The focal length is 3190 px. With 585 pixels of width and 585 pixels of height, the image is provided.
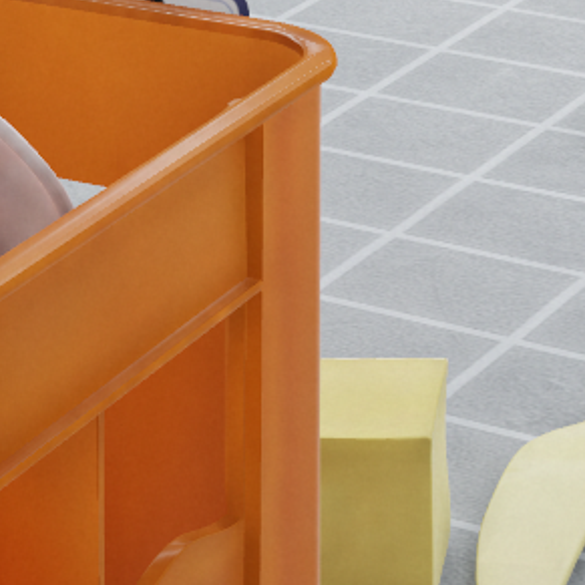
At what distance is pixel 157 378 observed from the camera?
46.2 cm

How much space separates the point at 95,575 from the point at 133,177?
52 millimetres

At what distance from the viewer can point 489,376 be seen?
0.639m

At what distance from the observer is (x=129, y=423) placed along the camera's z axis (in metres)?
0.467

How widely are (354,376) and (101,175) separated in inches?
4.47

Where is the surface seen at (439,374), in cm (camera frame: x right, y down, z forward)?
(2.5, 1.4, 55.5)

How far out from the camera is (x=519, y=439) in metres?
0.613

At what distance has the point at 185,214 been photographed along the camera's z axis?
398mm

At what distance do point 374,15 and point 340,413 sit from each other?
318mm

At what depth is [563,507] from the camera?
0.576m

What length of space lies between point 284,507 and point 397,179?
0.307 m

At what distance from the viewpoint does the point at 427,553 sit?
0.540 metres

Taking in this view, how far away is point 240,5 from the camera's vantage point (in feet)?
1.443

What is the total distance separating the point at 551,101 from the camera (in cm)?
78.5

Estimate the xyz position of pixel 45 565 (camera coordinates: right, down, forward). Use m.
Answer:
(-0.031, 0.034, 0.403)

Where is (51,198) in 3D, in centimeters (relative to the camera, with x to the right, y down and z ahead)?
(-2.8, -1.1, 37.6)

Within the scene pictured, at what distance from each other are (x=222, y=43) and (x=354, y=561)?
0.439 feet
